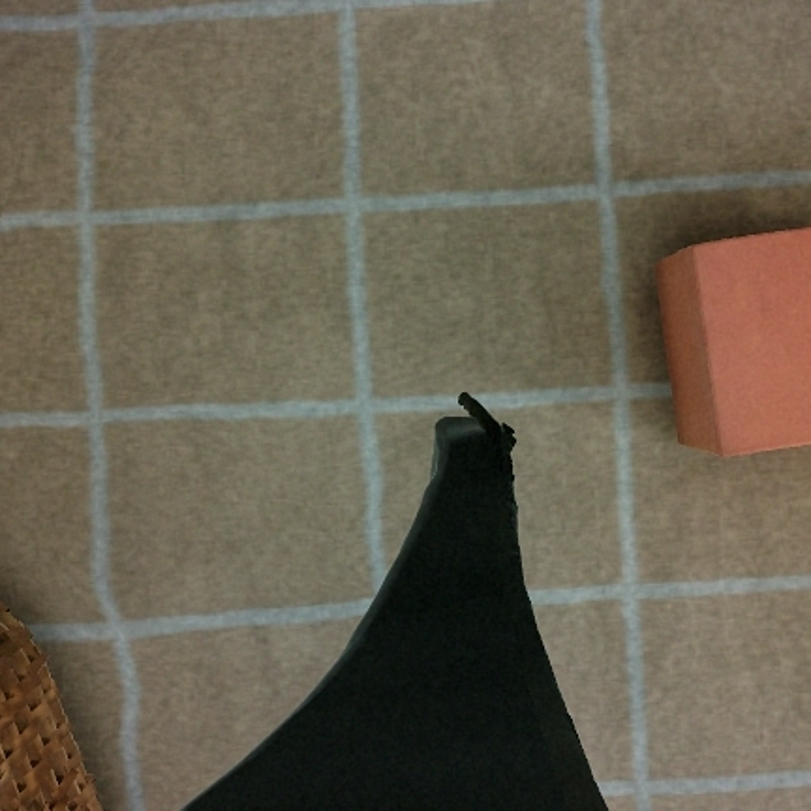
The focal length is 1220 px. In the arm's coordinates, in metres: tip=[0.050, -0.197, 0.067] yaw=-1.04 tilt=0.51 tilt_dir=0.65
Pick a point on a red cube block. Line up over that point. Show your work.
Red cube block: at (774, 318)
Going straight down, the gripper lands at: (631, 419)
Gap right in the image ~ 0.018 m
Gap up in the image ~ 0.019 m
Image right, in the arm's axes = (cos(yaw), sin(yaw)) = (cos(-1.04), sin(-1.04)) = (0.506, -0.862)
Image up, in the arm's axes = (-sin(yaw), cos(yaw)) = (0.862, 0.506)
Move = gap right * image right + gap up * image up = 0.018 * (0.506, -0.862) + 0.019 * (0.862, 0.506) = (0.025, -0.006) m
Goal = tip + move = (0.050, -0.197) + (0.025, -0.006) = (0.075, -0.203) m
Distance to move = sqrt(0.025**2 + (-0.006)**2) = 0.026 m
Already lined up (within 0.02 m)? 0.026 >= 0.02, so no
